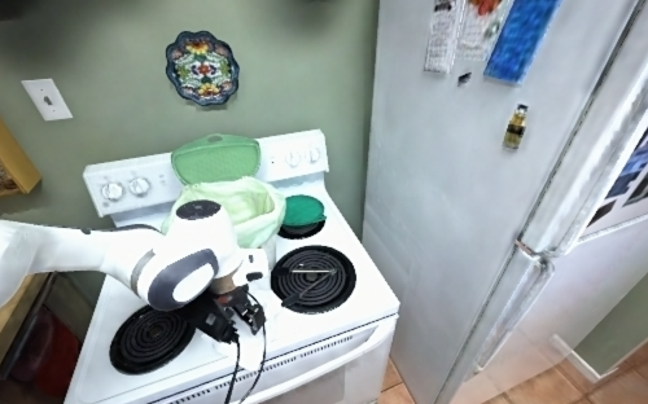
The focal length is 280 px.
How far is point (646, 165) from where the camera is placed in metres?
0.534

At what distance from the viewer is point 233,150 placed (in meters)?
0.953

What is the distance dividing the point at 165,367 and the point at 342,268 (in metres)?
0.483

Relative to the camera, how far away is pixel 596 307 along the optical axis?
1.019 metres

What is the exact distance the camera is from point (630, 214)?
64.2 cm

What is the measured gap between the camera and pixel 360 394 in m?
1.001

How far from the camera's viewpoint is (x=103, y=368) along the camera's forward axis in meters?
0.628

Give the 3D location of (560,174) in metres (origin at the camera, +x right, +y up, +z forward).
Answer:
(0.424, 0.050, 0.508)

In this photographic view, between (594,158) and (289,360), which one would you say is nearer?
(594,158)

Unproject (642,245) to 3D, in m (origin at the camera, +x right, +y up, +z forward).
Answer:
(0.901, -0.123, 0.801)

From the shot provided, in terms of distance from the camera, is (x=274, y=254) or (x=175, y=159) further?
(x=175, y=159)

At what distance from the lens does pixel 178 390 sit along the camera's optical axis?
0.608m

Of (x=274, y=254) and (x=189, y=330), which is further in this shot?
(x=274, y=254)

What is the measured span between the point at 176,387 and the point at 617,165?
0.907m

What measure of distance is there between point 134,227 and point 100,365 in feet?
1.304

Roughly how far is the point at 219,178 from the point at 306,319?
47.8 centimetres

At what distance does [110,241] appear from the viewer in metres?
0.441
